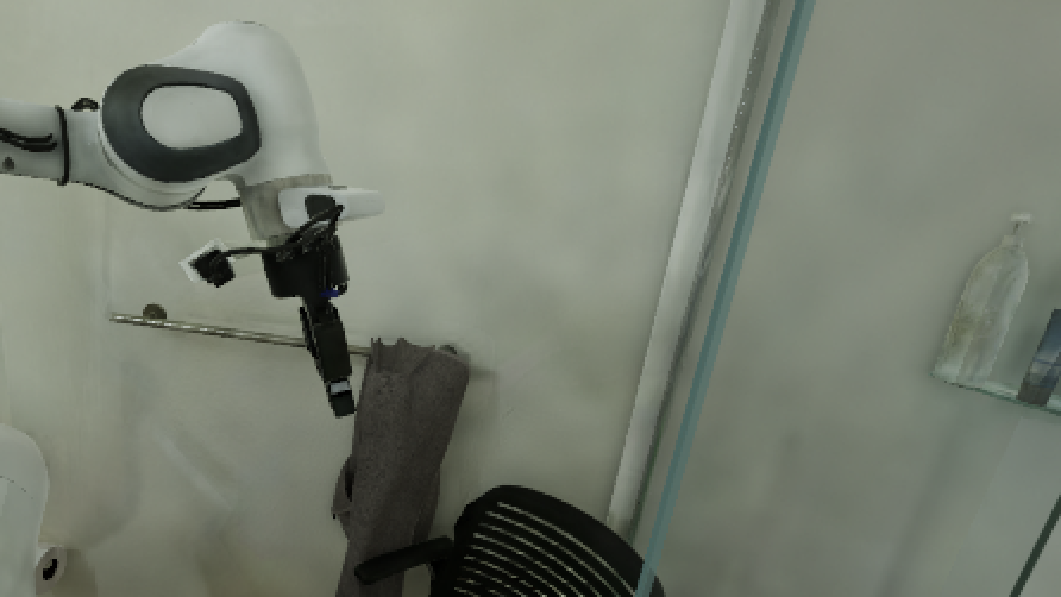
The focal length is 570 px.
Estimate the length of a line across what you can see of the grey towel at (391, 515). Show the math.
Physical size ~ 22.0 cm
Opposite edges: (333, 501), (432, 525)
Size in pixels = sqrt((432 - 333)**2 + (525 - 501)**2) = 102 px
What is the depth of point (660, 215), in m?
1.066
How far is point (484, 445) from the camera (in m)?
1.220
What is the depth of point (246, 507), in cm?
129.4
